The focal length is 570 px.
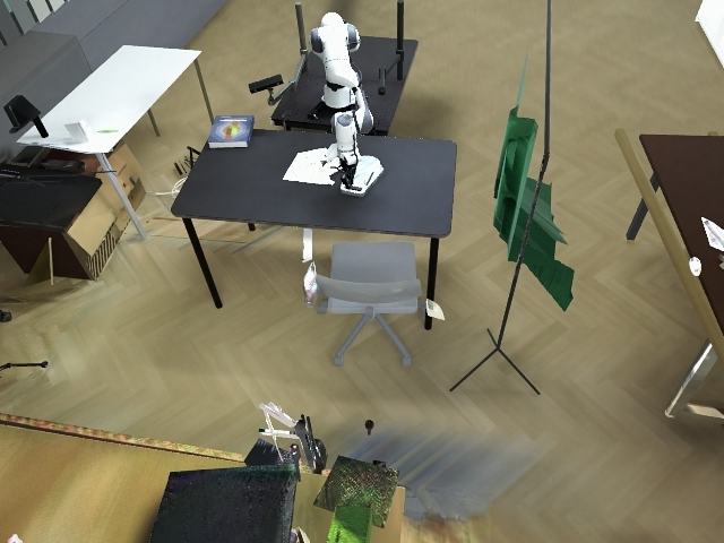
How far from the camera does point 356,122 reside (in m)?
2.437

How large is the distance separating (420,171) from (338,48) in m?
0.699

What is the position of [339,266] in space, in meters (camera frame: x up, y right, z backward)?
(0.025, -0.108, -2.786)

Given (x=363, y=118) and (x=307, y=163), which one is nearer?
(x=363, y=118)

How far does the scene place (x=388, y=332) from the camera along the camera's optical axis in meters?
2.909

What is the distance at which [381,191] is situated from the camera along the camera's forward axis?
8.791 ft

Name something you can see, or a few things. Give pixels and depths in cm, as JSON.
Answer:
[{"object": "blue book", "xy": [229, 135], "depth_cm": 295.3}, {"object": "grey chair", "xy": [408, 289], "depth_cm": 234.6}]

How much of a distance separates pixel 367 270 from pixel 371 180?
1.430 feet

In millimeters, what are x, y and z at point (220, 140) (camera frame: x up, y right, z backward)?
(674, -732, -2924)

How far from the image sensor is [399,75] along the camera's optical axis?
128.60 inches

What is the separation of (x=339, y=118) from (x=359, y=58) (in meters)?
1.301

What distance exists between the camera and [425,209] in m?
2.586

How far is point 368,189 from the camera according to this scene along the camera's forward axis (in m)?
2.682

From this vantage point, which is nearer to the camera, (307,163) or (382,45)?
(307,163)

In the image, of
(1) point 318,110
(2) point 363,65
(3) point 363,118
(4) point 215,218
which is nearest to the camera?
(3) point 363,118

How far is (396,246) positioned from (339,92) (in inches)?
34.40

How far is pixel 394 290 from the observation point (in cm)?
232.6

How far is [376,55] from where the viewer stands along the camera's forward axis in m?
3.491
